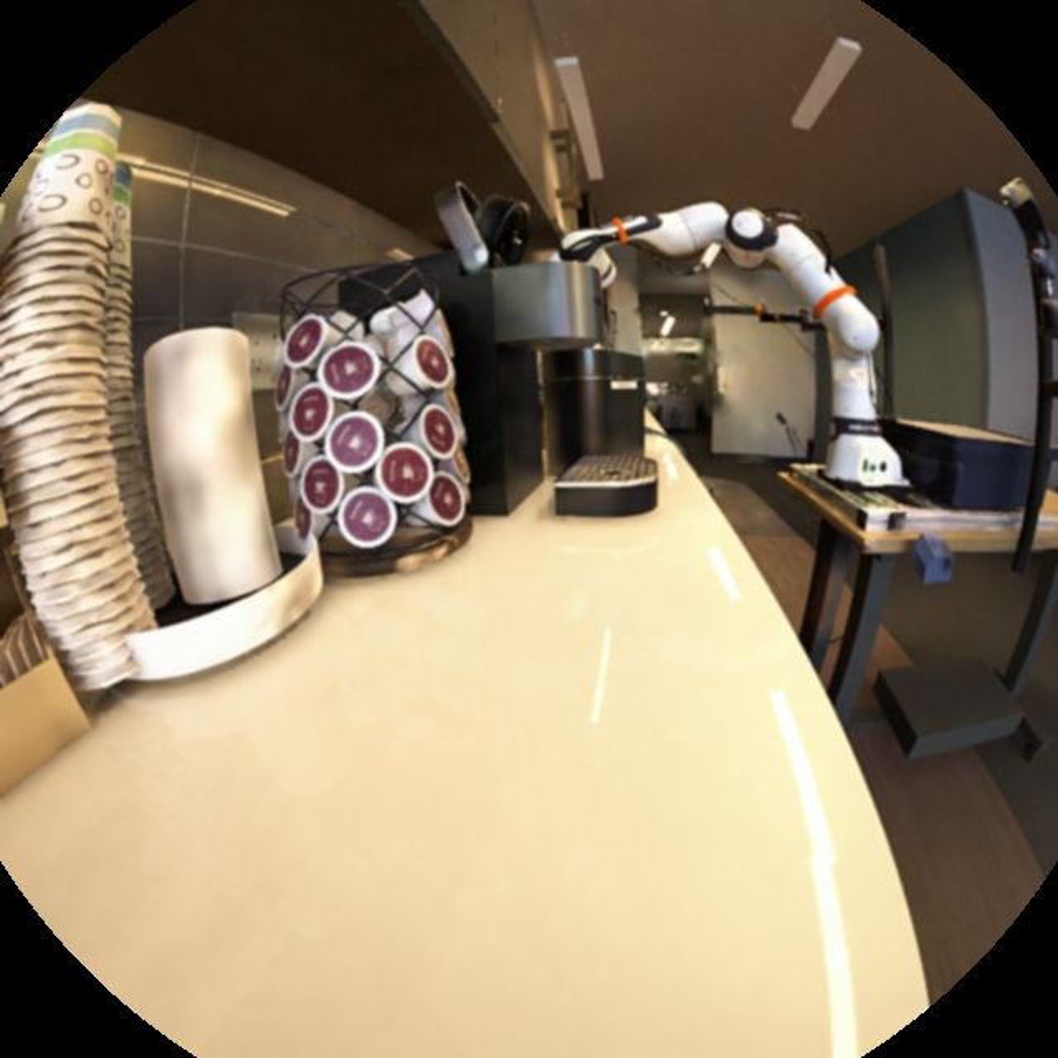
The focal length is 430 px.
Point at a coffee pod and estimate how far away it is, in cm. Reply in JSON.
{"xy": [395, 480], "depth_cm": 34.0}
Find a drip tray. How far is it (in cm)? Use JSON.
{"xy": [612, 493], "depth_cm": 47.5}
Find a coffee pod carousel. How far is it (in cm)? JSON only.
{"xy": [381, 538], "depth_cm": 34.6}
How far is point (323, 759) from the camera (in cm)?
16.2
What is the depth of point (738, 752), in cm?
15.4
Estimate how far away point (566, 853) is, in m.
0.12
